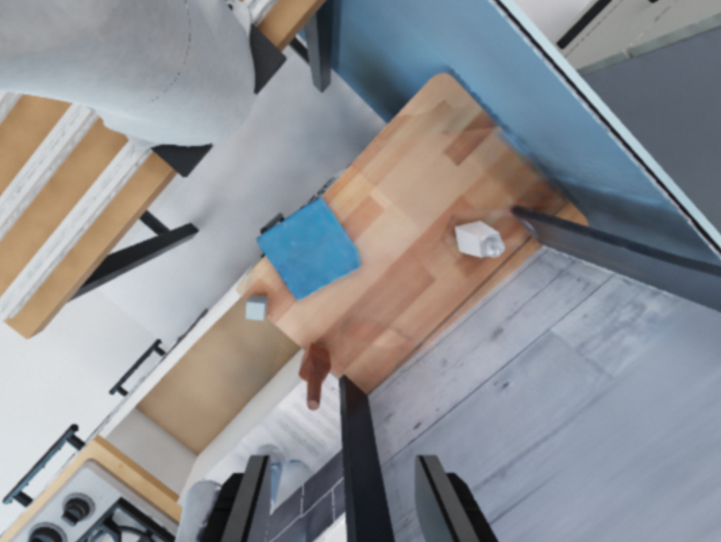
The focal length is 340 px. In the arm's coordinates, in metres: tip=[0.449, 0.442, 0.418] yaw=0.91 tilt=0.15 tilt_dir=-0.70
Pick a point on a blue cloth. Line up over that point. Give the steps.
Blue cloth: pixel (308, 264)
Where the gripper would land: (331, 252)
Error right in the picture ≈ -0.031 m
Error up in the picture ≈ -0.015 m
Picture right, in the arm's axes = (cos(yaw), sin(yaw)) = (cos(0.91), sin(0.91)) = (0.614, 0.790)
Picture up, in the arm's axes = (-sin(yaw), cos(yaw)) = (-0.790, 0.614)
Move = error right × picture right + error up × picture up = -0.031 × (0.614, 0.790) + (-0.015) × (-0.790, 0.614) = (-0.007, -0.034) m
Target = tip + move = (0.449, 0.442) + (-0.007, -0.034) = (0.442, 0.408) m
Distance to move = √((-0.007)² + (-0.034)²) = 0.035 m
Lined up before moving (within 0.02 m)? 0.035 ≥ 0.02, so no
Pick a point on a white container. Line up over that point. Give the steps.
White container: pixel (477, 237)
Where the gripper would land: (331, 252)
Error right in the picture ≈ 0.168 m
Error up in the picture ≈ 0.032 m
Picture right, in the arm's axes = (cos(yaw), sin(yaw)) = (cos(0.91), sin(0.91)) = (0.614, 0.790)
Picture up, in the arm's axes = (-sin(yaw), cos(yaw)) = (-0.790, 0.614)
Move = error right × picture right + error up × picture up = 0.168 × (0.614, 0.790) + 0.032 × (-0.790, 0.614) = (0.078, 0.152) m
Target = tip + move = (0.449, 0.442) + (0.078, 0.152) = (0.527, 0.594) m
Distance to move = √(0.078² + 0.152²) = 0.171 m
Lined up before moving (within 0.02 m)? 0.171 ≥ 0.02, so no
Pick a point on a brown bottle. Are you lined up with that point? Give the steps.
Brown bottle: pixel (319, 366)
Where the gripper would land: (331, 252)
Error right in the picture ≈ -0.016 m
Error up in the picture ≈ -0.136 m
Picture right, in the arm's axes = (cos(yaw), sin(yaw)) = (cos(0.91), sin(0.91)) = (0.614, 0.790)
Picture up, in the arm's axes = (-sin(yaw), cos(yaw)) = (-0.790, 0.614)
Move = error right × picture right + error up × picture up = -0.016 × (0.614, 0.790) + (-0.136) × (-0.790, 0.614) = (0.098, -0.096) m
Target = tip + move = (0.449, 0.442) + (0.098, -0.096) = (0.547, 0.346) m
Distance to move = √(0.098² + (-0.096)²) = 0.137 m
Lined up (within 0.02 m)? 0.137 ≥ 0.02, so no
